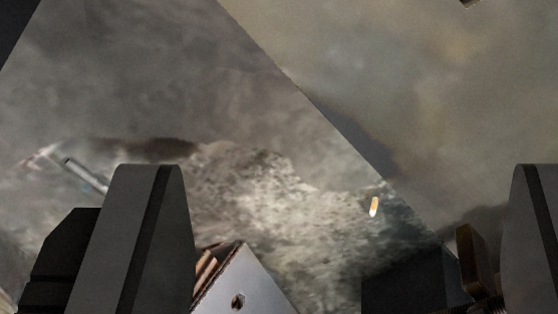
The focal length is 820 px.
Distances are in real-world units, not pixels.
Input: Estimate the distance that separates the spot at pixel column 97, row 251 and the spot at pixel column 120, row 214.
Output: Roughly 0.6 centimetres
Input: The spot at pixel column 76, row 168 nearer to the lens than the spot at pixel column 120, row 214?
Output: No
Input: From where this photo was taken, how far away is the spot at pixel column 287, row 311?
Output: Roughly 127.4 centimetres
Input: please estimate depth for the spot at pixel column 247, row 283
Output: Roughly 120.8 centimetres
